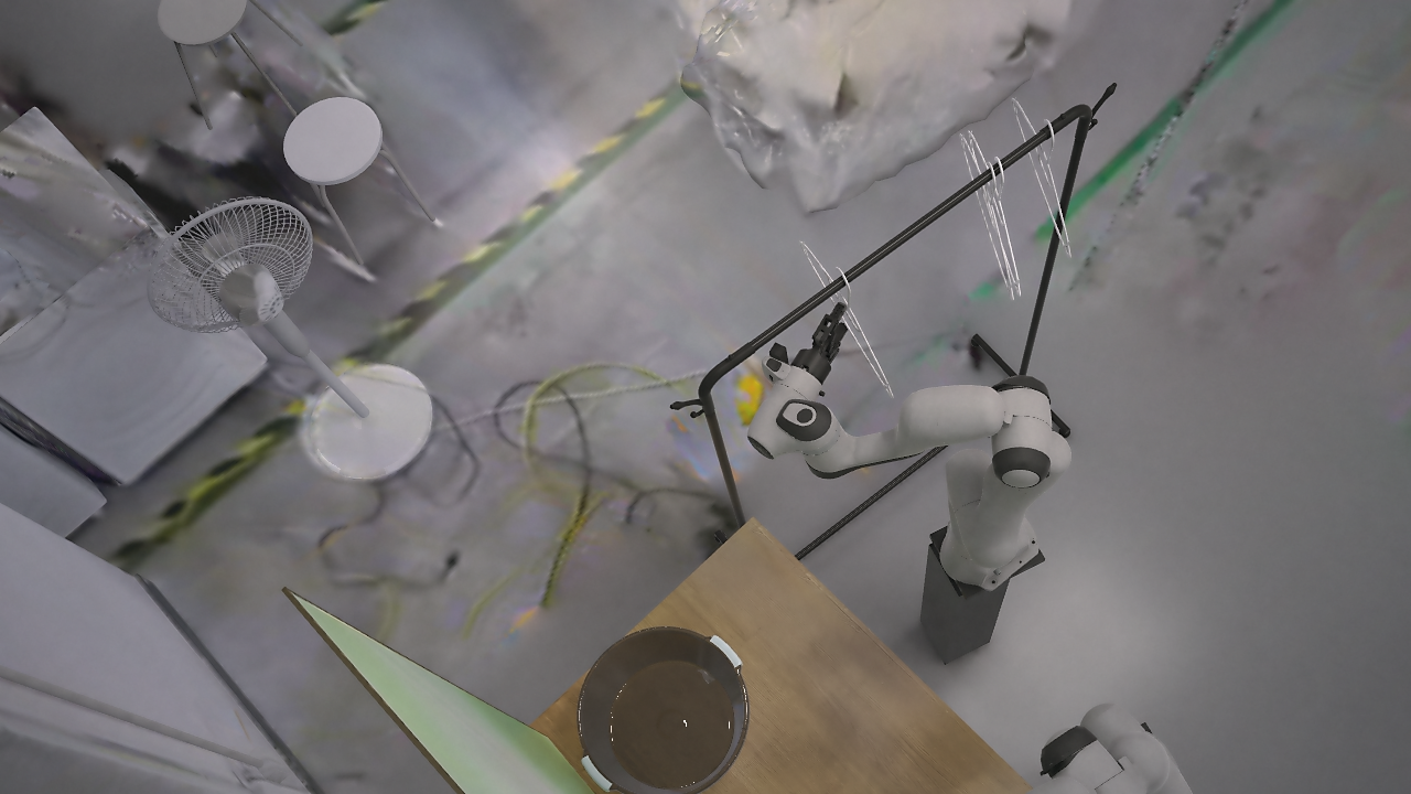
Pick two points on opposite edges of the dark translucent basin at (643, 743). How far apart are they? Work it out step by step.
Actual size ≈ 37.4 cm
Edge pixels: (576, 710), (749, 710)
Size in the image = 749 - 576 = 173 px
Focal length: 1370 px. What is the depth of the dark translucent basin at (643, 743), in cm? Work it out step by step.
Depth = focal length × actual size / size in the image = 1370 × 37.4 / 173 = 296.2 cm
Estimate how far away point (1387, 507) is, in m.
3.800
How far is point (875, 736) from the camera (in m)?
3.015
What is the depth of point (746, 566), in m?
3.203
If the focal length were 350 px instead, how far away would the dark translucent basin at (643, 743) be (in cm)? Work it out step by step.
Depth = focal length × actual size / size in the image = 350 × 37.4 / 173 = 75.7 cm
